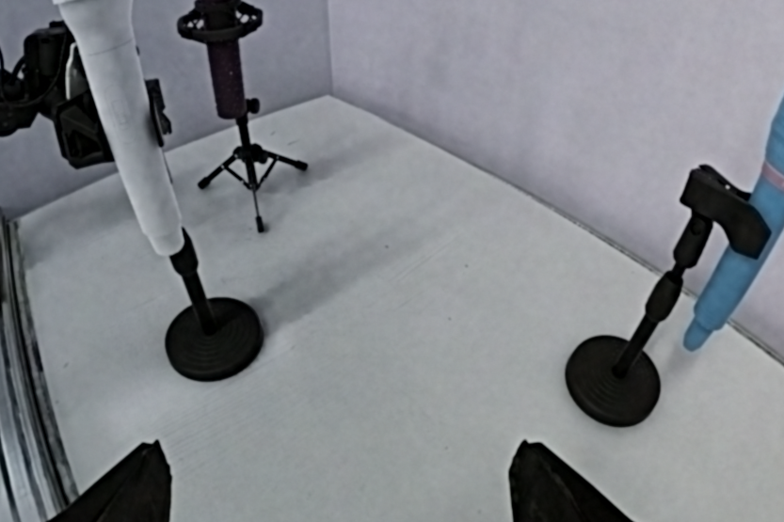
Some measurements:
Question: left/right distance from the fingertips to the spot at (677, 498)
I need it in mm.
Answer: right by 310 millimetres

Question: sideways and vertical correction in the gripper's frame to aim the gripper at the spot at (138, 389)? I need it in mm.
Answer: left by 215 millimetres, then down by 239 millimetres

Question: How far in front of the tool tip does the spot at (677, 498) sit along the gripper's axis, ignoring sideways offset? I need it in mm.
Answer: roughly 105 millimetres

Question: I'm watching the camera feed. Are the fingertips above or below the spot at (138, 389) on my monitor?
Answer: below

